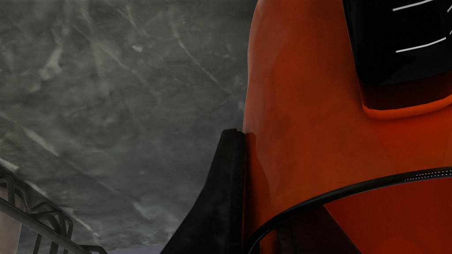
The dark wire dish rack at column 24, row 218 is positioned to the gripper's left.
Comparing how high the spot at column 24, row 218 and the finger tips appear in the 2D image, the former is lower.
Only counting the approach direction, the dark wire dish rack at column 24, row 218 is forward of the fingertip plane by 7.1 cm.
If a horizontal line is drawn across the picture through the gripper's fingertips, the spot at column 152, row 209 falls below it.
